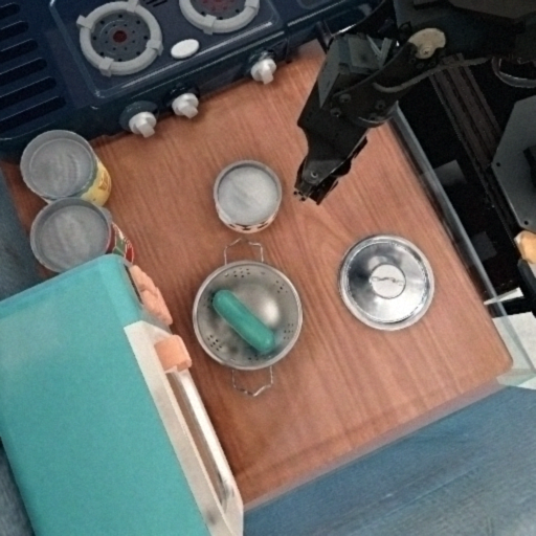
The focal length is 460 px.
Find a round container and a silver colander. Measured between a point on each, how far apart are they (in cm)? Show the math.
Round container: pixel (257, 184), depth ≈ 46.2 cm
Silver colander: pixel (204, 318), depth ≈ 43.2 cm
Difference in the image plane ≈ 13.9 cm
Depth difference = 46.2 − 43.2 = 3.0 cm
Total distance = √(difference in the image plane² + depth difference²) = √(13.9² + 3.0²) = 14.2 cm
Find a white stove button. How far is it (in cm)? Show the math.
Pixel: (177, 51)
Edges: (171, 53), (198, 44)
Size in the image = √((198 − 171)² + (53 − 44)²) = 28 px
Physical size ≈ 2.9 cm
Distance = focal length × physical size / size in the image = 460 × 2.9 / 28 = 47.6 cm
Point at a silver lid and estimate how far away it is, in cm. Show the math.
Pixel: (386, 277)
Edges: (385, 233), (385, 330)
Size in the image = 330 − 233 = 97 px
Physical size ≈ 10.0 cm
Distance = focal length × physical size / size in the image = 460 × 10.0 / 97 = 47.4 cm
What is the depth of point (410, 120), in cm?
79.5
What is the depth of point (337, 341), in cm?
45.9
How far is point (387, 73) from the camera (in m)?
0.251
